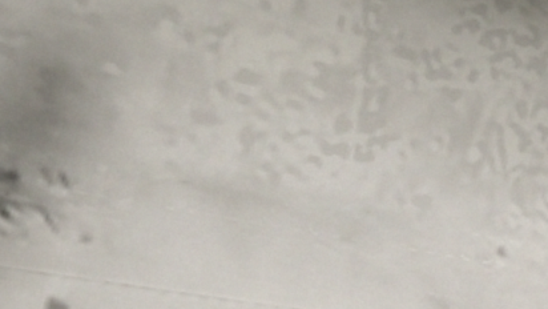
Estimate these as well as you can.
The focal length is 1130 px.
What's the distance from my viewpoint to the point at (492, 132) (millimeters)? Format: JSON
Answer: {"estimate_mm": 811}
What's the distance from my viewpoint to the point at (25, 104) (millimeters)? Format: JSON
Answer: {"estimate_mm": 696}
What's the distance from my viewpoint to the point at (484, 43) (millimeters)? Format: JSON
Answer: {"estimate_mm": 802}
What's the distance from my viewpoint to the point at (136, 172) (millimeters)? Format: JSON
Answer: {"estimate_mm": 724}
